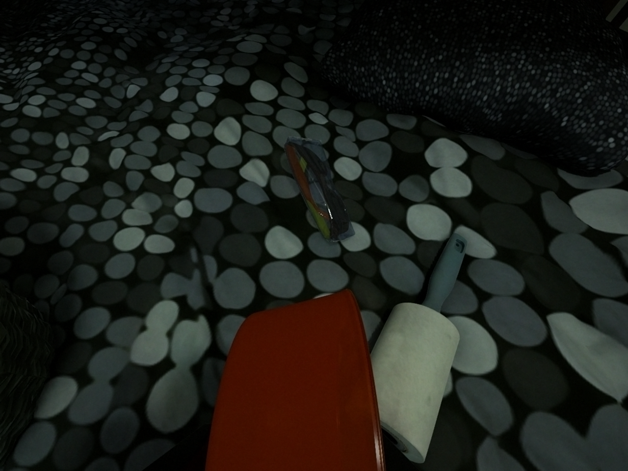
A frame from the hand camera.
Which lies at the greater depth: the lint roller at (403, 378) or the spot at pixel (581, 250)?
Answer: the spot at pixel (581, 250)
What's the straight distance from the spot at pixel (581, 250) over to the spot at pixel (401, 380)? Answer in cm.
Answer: ~31.4 cm
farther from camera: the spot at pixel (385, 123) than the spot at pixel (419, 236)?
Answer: yes
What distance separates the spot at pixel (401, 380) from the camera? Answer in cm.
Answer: ~20.4 cm
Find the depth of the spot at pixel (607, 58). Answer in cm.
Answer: ~38.5 cm
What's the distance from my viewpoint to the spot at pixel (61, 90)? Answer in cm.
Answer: ~40.6 cm
